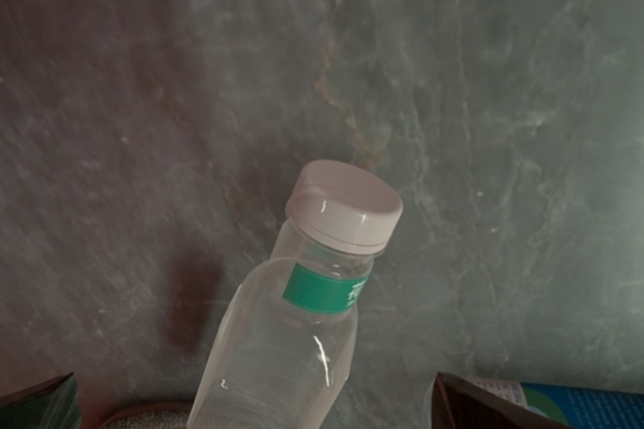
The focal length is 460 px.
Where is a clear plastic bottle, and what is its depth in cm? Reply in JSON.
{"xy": [292, 337], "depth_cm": 17.4}
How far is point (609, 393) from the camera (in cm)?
21.1
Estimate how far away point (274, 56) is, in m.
0.178
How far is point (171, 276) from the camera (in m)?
0.241
